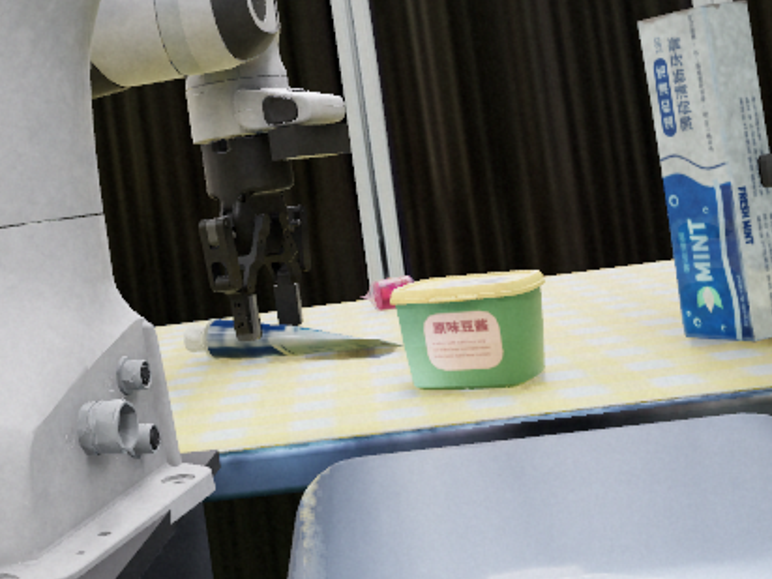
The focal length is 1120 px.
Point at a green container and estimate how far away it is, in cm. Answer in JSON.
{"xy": [467, 317], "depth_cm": 69.3}
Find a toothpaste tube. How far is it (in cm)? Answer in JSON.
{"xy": [280, 336], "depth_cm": 93.2}
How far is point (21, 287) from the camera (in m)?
0.505
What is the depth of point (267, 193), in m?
0.957
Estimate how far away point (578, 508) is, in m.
0.349
